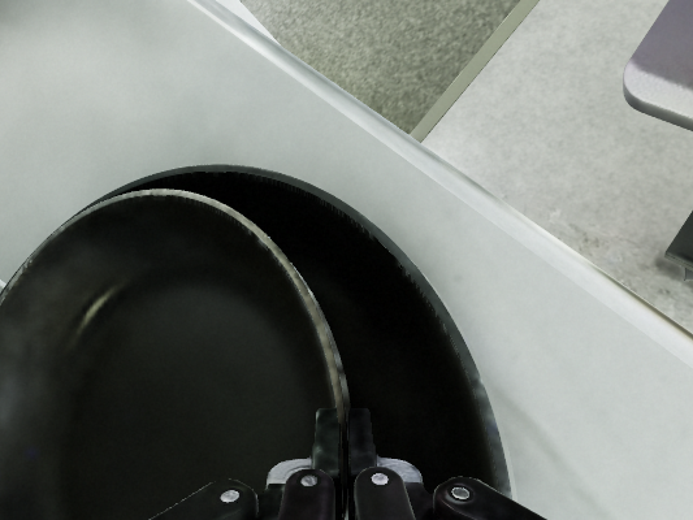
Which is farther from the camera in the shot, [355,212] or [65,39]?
[65,39]

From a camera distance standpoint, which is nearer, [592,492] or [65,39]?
[592,492]

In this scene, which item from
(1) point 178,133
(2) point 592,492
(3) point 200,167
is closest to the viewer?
(2) point 592,492

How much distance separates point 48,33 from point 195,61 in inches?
5.76

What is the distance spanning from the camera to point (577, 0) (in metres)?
1.218

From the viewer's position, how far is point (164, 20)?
1.151 feet

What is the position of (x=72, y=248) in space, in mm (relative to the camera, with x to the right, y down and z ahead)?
(-126, -5, 261)

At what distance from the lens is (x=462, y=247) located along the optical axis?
23.9 centimetres

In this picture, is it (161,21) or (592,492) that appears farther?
(161,21)

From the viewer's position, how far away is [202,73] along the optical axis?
0.326 meters

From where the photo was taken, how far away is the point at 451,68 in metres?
1.304

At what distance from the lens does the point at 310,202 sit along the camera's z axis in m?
0.227

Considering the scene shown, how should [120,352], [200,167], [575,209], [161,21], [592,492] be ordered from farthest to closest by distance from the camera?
[575,209]
[161,21]
[120,352]
[200,167]
[592,492]

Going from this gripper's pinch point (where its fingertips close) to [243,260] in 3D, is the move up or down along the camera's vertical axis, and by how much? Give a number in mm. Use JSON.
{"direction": "up", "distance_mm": 56}

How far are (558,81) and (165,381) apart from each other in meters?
1.155

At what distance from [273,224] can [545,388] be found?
5.22 inches

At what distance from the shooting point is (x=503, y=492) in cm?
16.5

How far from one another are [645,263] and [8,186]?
1.017 meters

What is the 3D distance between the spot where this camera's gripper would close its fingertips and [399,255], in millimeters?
62

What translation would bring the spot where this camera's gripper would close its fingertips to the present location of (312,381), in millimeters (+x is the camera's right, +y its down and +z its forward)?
(-11, -11, 30)

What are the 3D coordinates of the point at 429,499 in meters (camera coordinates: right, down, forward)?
(0.020, 0.058, 0.140)

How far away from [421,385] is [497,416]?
0.051m

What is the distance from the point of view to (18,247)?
35.8cm

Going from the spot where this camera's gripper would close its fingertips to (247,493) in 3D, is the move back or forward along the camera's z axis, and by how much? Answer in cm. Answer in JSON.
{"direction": "back", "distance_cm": 5.2}

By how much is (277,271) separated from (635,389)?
0.436 feet

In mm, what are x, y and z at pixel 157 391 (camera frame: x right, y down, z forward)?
(-83, 58, 251)

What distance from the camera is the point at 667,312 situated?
101.5 cm
